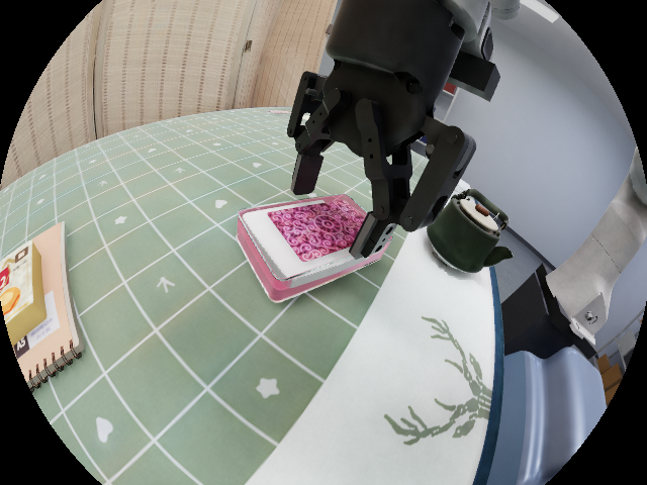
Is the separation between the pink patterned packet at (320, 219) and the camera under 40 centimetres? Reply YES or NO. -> YES.
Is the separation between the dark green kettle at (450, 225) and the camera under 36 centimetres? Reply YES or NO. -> YES.
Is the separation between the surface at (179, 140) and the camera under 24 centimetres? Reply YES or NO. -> NO.
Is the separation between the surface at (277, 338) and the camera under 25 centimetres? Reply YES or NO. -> YES.
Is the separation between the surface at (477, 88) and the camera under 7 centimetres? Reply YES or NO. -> NO.
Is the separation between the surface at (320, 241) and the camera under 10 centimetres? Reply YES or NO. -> NO.
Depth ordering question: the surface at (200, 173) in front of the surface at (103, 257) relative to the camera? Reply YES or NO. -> NO.
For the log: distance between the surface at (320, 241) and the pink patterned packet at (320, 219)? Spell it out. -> Three centimetres.
